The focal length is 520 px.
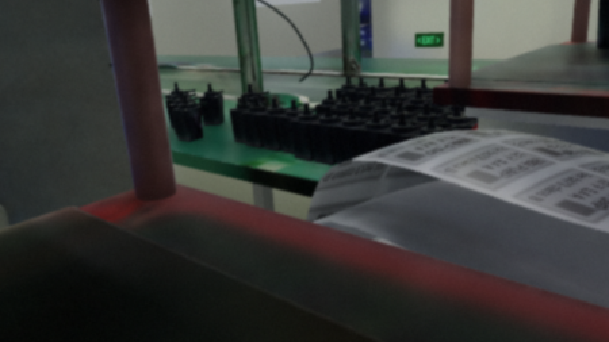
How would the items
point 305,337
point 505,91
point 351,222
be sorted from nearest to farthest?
point 305,337, point 351,222, point 505,91

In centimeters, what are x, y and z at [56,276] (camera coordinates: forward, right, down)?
(8.8, -4.3, 1.8)

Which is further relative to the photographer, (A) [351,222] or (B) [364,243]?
(A) [351,222]

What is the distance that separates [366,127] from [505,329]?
0.692m

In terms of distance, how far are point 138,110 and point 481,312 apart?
0.082 metres

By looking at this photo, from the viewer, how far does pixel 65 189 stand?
60.2 cm

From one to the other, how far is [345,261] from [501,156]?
0.072 meters

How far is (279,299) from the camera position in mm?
77

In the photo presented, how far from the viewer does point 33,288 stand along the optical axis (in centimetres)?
8.5

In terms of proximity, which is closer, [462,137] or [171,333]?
[171,333]

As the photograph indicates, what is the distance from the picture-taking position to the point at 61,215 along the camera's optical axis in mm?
116

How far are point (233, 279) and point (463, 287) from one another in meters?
0.036

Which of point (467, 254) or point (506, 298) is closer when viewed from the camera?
point (506, 298)

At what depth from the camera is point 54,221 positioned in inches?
4.45

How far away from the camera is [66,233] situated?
0.348 feet

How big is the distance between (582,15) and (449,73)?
0.182 m

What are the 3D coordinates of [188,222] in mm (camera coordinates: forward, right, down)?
(108, -24, 11)

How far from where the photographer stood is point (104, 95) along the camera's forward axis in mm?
621

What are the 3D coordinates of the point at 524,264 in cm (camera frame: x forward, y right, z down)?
(11.7, 4.9, 2.1)

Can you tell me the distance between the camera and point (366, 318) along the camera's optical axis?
0.072 m

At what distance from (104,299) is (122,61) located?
5.5 centimetres

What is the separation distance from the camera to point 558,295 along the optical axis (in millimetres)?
75

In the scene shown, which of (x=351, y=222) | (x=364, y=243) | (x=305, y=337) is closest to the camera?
(x=305, y=337)
